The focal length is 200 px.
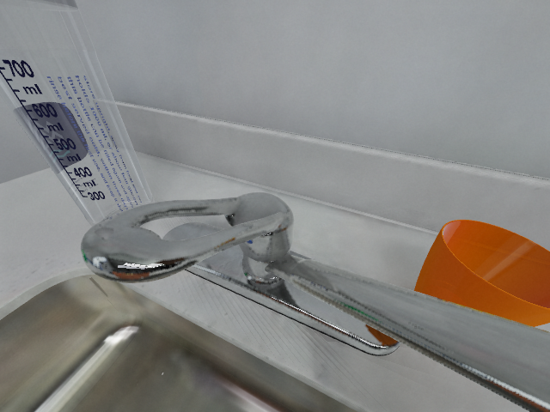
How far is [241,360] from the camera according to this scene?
8.41 inches

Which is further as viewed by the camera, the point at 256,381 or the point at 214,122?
the point at 214,122

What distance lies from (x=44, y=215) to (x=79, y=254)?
10.9 cm

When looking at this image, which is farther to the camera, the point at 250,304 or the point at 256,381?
the point at 256,381

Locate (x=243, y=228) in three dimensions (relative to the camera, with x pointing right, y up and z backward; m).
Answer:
(-0.011, -0.008, -0.071)

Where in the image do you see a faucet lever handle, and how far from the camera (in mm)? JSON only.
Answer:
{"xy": [269, 239], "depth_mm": 120}

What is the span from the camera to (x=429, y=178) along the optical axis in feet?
0.772

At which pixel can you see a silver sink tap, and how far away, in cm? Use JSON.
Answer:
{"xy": [492, 360], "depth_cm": 5.2}

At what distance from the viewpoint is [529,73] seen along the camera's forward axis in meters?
0.173

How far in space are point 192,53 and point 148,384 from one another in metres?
0.434

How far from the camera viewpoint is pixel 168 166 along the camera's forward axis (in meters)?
0.379

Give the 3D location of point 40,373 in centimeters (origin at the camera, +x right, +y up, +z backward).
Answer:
(-25.1, -18.0, -21.3)

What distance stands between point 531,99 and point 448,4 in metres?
0.114

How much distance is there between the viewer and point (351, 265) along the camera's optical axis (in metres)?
0.220

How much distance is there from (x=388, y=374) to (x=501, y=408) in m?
0.072

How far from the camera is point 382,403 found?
0.133 m

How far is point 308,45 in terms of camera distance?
22.1 cm

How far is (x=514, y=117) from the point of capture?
0.191 m
